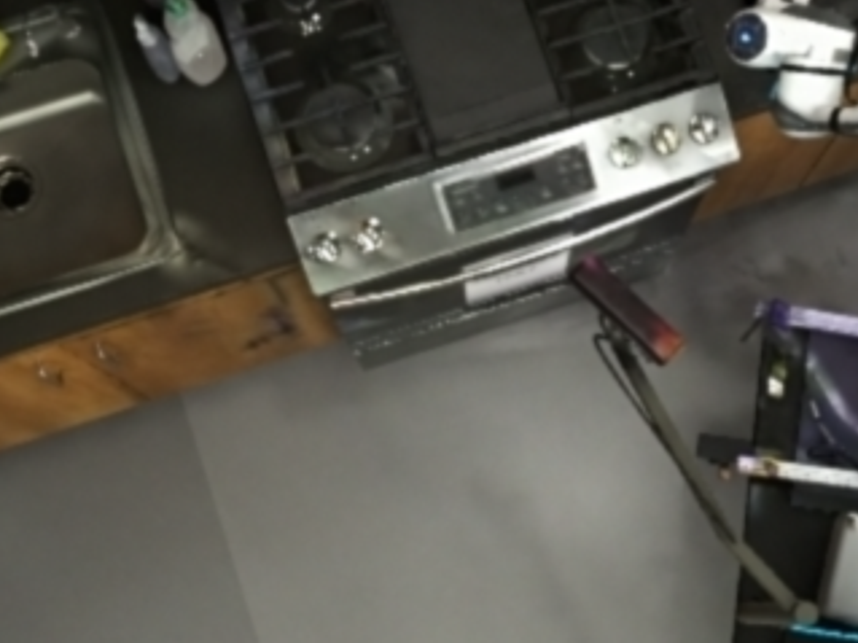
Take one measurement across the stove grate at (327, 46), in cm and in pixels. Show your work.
Physical size ≈ 25.5 cm
Edge pixels: (241, 75), (389, 26)
Apparent size = √((389 − 241)² + (75 − 26)²) = 156 px
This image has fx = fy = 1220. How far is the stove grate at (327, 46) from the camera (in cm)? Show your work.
Depth = focal length × physical size ÷ apparent size = 1220 × 25.5 ÷ 156 = 199.4 cm
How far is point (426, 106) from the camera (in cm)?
199.3
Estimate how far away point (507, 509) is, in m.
2.85
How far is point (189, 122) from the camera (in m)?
2.06
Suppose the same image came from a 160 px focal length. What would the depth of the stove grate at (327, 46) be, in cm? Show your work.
Depth = focal length × physical size ÷ apparent size = 160 × 25.5 ÷ 156 = 26.2 cm
